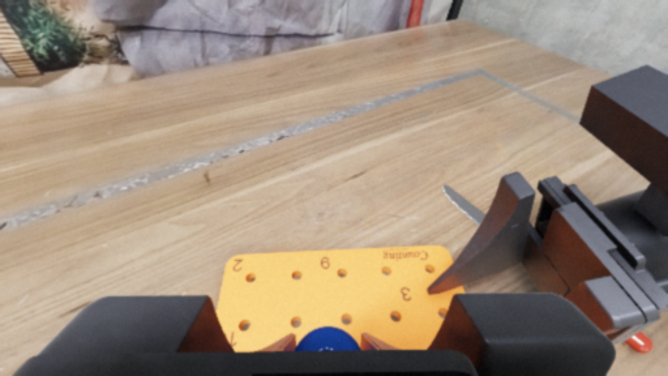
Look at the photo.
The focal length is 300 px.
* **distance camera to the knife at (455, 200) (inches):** 13
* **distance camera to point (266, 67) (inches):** 22
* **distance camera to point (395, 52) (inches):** 25
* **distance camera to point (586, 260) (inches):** 6
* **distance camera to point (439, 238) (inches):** 12
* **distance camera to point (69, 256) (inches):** 11
